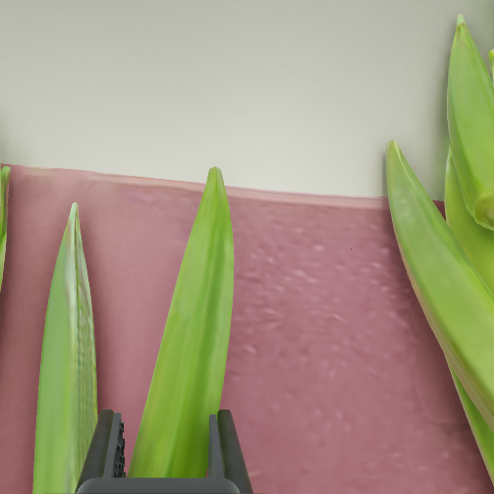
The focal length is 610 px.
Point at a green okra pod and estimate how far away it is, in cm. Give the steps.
Pixel: (204, 263)
Edges: (167, 320), (229, 336)
Apparent span = sqrt((229 - 167)^2 + (336 - 320)^2) = 64 px
Real span: about 2.1 cm
Distance = focal length * real span / apparent span = 610 * 2.1 / 64 = 20.0 cm
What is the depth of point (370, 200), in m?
0.276
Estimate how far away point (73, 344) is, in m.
0.234
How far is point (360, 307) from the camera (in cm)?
25.5
